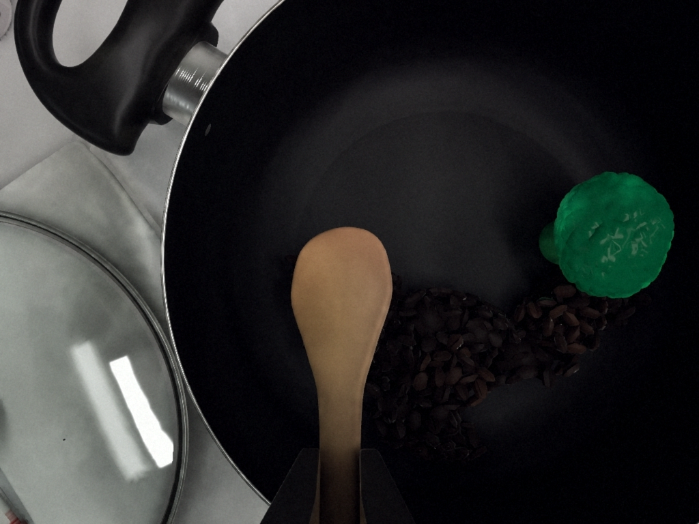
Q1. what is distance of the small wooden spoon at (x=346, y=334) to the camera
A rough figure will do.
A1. 0.14 meters

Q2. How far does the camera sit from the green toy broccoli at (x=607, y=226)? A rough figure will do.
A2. 0.23 meters

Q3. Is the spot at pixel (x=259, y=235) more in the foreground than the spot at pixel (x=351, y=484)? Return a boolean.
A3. false

